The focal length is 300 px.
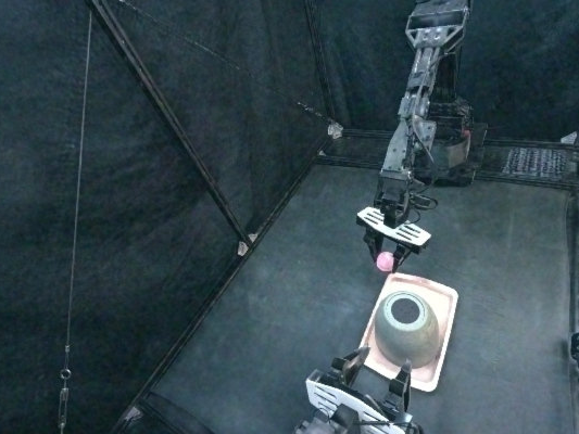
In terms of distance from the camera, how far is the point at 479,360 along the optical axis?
524 millimetres

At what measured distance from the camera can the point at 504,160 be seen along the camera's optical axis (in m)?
0.835

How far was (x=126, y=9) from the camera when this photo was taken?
529 millimetres

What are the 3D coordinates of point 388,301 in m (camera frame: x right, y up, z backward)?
(0.180, -0.152, -0.534)

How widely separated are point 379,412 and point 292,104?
85.4cm

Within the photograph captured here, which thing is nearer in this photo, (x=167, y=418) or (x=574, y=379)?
(x=574, y=379)

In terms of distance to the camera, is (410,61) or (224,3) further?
(410,61)

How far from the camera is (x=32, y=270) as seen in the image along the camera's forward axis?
0.494m

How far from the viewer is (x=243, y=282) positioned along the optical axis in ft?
2.660

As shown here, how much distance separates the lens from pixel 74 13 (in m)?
0.472

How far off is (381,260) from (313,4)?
793 mm

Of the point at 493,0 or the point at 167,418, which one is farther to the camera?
the point at 493,0

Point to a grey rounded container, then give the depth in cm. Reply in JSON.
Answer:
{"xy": [407, 314], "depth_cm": 50.9}

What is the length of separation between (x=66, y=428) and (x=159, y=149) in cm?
54.0

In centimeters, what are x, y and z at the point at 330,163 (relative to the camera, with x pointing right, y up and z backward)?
(15.0, 19.1, -106.1)

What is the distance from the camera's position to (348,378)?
465 millimetres

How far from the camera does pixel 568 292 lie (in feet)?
1.812

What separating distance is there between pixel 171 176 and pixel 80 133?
0.599 ft
